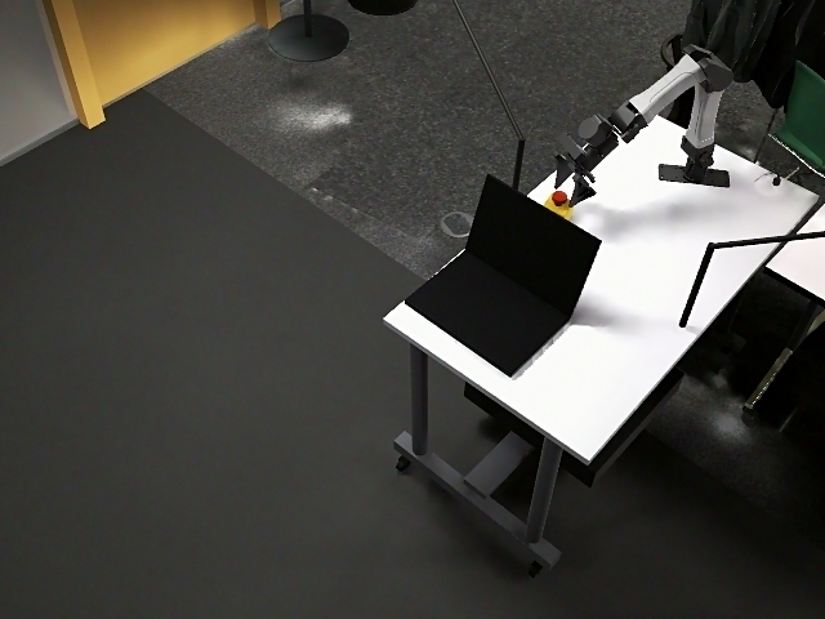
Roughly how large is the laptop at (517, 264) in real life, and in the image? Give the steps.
Actual span ≈ 38.3 cm
Opposite edges: (464, 345), (552, 211)
Apparent span = sqrt((552 - 464)^2 + (345 - 211)^2) = 160 px
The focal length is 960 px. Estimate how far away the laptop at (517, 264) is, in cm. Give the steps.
Distance = focal length * actual span / apparent span = 960 * 38.3 / 160 = 229.8 cm
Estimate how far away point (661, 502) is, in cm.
290.9
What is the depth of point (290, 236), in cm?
360.0
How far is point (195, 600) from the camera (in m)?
2.679
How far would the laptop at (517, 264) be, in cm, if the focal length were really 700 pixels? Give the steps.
Distance = focal length * actual span / apparent span = 700 * 38.3 / 160 = 167.6 cm
